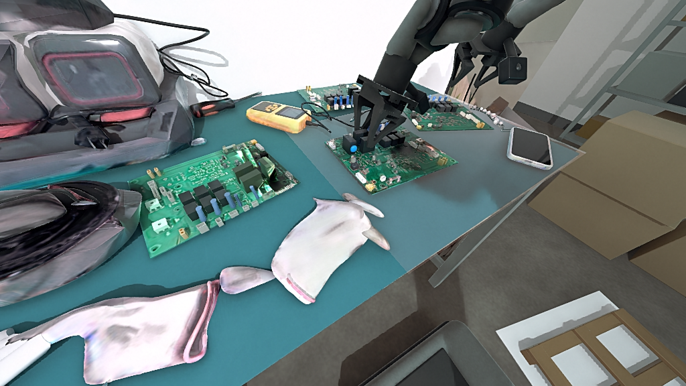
Q1. If you measured straight from the green circuit board at pixel (395, 151) to the yellow handheld meter at pixel (264, 115) with a ruler, what would you get? Answer in cm.
A1. about 29.5 cm

Q2. If you measured straight from pixel (180, 196) to the white glove at pixel (177, 336) with a ruler, what would you get? Answer in cm.
A2. about 17.4 cm

Q3. If you measured straight from pixel (450, 247) to the black power plug at pixel (89, 132) with a ruler, what would you get? Answer in cm.
A3. about 120.8 cm

Q4. If you measured straight from the white phone at pixel (522, 149) to pixel (245, 313) with a ruler, what would you get? Answer in cm.
A4. about 57.3 cm

